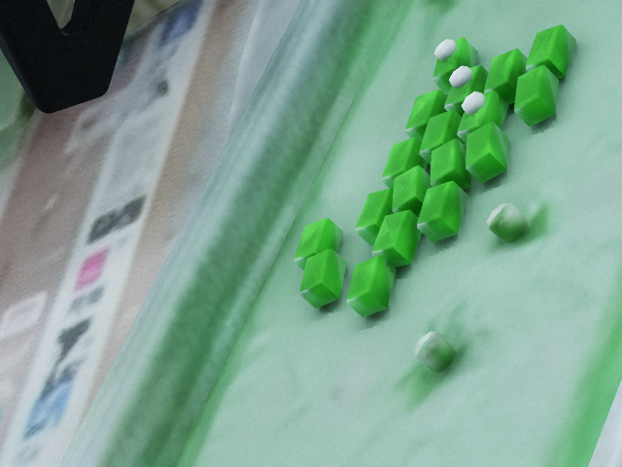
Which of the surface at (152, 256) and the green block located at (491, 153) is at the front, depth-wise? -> Looks like the green block located at (491, 153).
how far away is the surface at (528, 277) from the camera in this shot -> Around 52.3 cm.
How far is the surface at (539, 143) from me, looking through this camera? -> I'd estimate 55.7 cm.
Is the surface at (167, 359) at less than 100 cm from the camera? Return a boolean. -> true
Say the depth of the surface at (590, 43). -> The depth is 57.1 cm.
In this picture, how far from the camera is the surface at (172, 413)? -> That's 59.1 cm.
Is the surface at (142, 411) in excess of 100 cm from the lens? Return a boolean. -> false
